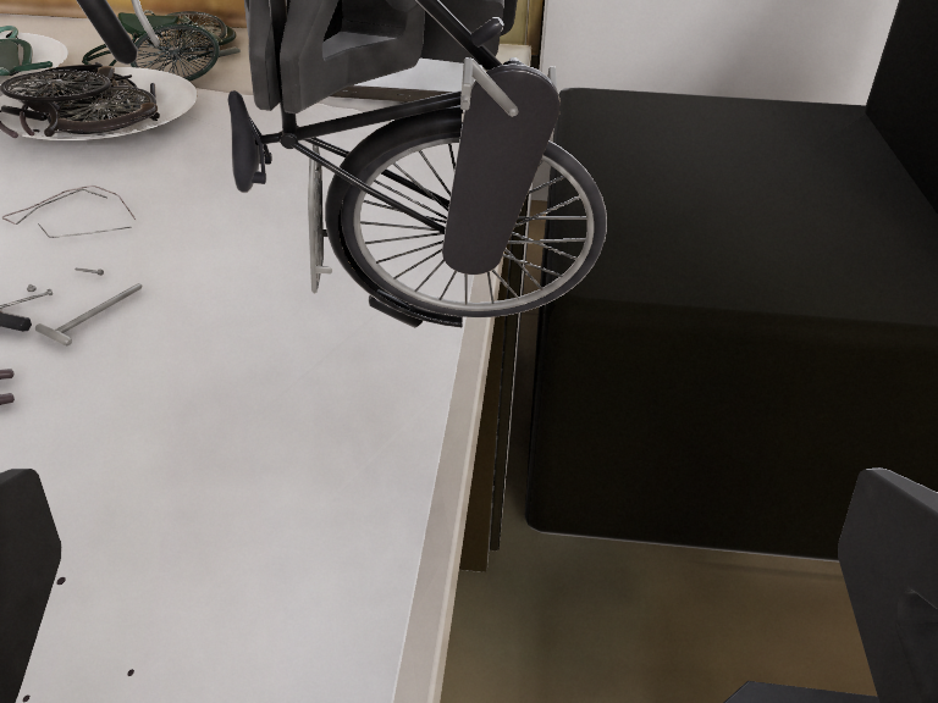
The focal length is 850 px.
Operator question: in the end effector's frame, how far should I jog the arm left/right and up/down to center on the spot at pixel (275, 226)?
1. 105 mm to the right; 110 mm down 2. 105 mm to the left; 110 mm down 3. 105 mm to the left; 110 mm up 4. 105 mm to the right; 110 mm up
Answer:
2
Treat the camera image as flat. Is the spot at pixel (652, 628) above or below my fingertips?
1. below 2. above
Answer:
1
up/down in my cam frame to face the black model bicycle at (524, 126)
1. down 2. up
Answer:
2
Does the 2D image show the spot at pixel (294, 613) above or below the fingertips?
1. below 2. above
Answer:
1
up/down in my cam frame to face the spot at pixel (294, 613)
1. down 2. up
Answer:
1
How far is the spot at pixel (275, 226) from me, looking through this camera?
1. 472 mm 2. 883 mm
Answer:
1
